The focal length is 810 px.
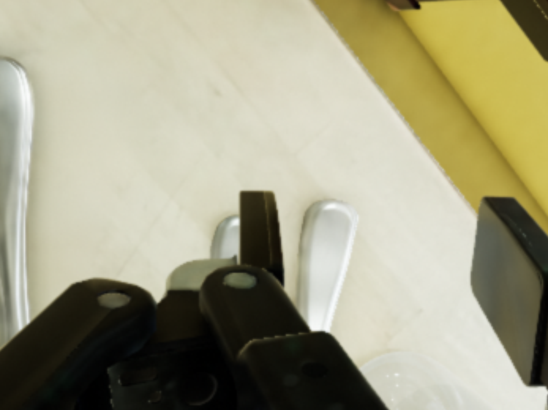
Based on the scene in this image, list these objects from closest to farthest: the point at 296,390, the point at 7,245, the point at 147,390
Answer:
the point at 296,390
the point at 147,390
the point at 7,245

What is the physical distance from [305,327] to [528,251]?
0.167ft

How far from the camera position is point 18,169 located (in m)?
0.285

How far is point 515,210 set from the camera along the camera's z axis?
15.6cm

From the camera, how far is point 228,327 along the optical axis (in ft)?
0.353

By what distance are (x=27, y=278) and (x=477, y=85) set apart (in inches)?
14.19

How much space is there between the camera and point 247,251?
13.5cm

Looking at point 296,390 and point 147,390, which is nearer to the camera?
point 296,390

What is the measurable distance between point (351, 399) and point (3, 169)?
0.224m

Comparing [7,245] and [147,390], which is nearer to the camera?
[147,390]

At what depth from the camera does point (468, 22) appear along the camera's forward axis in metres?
0.492

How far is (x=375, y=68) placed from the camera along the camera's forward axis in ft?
1.858

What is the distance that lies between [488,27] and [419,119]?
11.8cm

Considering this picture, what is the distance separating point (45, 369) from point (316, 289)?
0.790 feet

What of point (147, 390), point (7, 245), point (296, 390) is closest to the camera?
point (296, 390)

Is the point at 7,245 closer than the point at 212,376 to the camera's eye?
No

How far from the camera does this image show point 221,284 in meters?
0.117

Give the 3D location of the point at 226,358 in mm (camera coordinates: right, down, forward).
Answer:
(-6, 20, 107)

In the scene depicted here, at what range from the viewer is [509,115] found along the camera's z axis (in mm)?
548

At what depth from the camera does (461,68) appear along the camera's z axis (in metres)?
0.551

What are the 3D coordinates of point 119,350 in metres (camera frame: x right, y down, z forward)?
(-0.020, 0.019, 0.107)

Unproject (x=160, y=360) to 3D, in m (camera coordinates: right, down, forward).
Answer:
(-0.016, 0.021, 0.112)

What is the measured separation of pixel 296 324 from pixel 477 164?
1.708 feet
